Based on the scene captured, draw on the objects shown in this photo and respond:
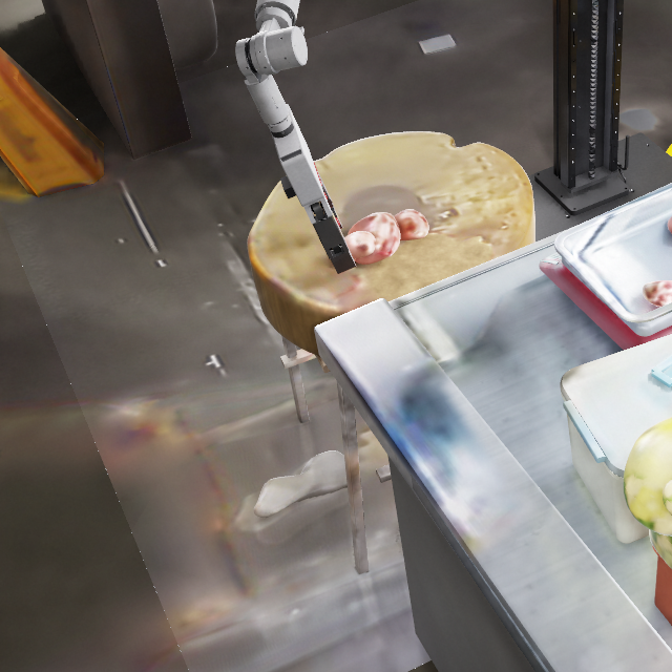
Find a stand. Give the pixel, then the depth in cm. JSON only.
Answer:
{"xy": [359, 557], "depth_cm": 272.7}

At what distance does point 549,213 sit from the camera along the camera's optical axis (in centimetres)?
298.6

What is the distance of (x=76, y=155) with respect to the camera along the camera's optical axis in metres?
4.03

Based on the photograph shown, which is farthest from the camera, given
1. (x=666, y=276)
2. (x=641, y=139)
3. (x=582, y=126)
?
(x=641, y=139)

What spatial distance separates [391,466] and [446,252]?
437mm

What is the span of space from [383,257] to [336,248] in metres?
0.13

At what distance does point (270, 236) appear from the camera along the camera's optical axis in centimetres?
245.3

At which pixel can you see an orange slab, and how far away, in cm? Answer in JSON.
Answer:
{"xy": [57, 137], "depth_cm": 400.0}

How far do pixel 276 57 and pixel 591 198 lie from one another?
1241 mm

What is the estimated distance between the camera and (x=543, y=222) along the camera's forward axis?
2966 millimetres

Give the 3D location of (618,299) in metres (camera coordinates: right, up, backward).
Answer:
(0.455, 0.058, -1.929)

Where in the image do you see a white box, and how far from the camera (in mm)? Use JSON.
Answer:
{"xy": [588, 469], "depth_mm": 1741}

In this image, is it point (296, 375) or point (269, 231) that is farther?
point (296, 375)

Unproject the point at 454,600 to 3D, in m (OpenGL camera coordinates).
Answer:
(0.214, -0.478, -2.168)

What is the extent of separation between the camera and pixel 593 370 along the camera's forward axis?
1725 millimetres

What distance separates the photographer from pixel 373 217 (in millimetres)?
2376

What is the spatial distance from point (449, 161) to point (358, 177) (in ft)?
0.65

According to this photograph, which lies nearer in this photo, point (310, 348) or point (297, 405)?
point (310, 348)

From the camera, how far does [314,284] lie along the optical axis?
7.635 ft

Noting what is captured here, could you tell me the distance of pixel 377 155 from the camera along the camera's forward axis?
8.560 feet
